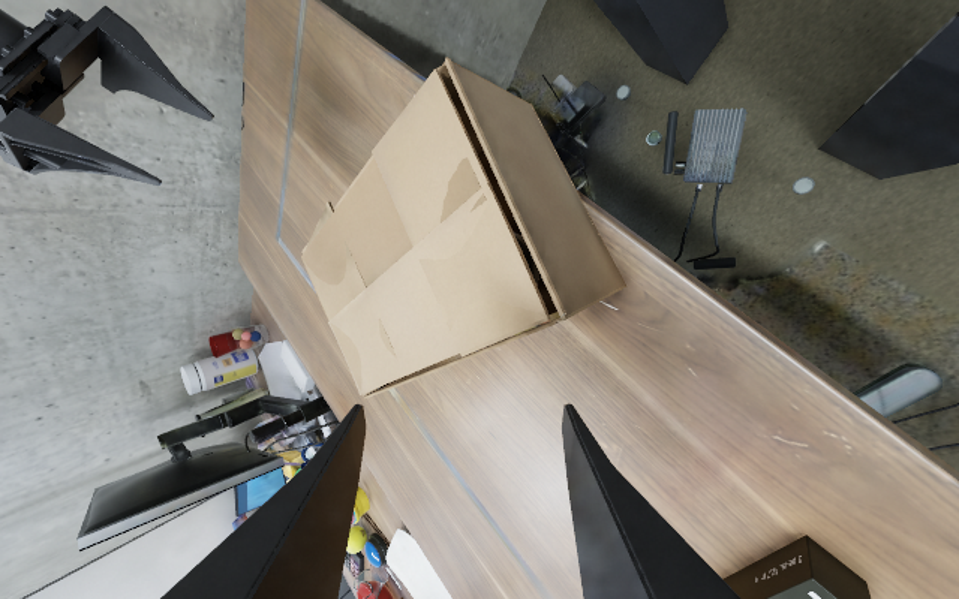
distance camera to pixel (x=382, y=381):
383 millimetres
range to the brown cardboard box located at (x=393, y=262) from gripper tips:
229 millimetres
gripper advance to level with pixel (x=742, y=568):
102 millimetres
pixel (x=953, y=541) forward separation from the jaw tips along the gripper's pointing direction:
53 millimetres
